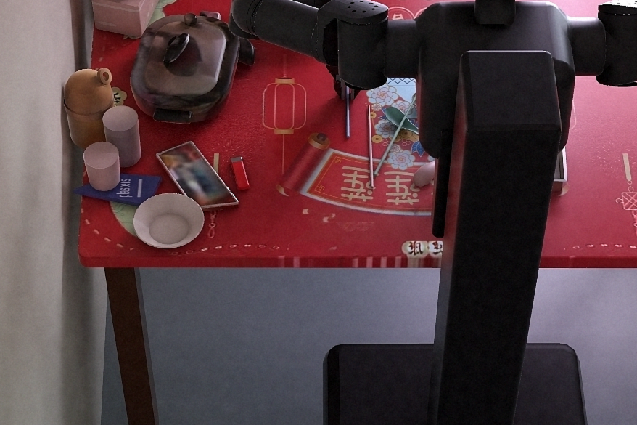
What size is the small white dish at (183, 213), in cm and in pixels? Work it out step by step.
Physical span ~ 14.0 cm
Opposite edges: (132, 220), (204, 220)
Span in pixels = 204 - 132 = 72 px
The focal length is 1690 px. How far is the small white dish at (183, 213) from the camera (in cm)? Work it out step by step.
Depth = focal length * physical span / span in pixels = 1690 * 14.0 / 72 = 328.6 cm
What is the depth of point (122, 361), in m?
3.63
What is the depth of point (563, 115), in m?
2.85
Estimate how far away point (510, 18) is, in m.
2.86
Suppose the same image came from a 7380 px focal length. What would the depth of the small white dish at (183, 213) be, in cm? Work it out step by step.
Depth = focal length * physical span / span in pixels = 7380 * 14.0 / 72 = 1435.0 cm
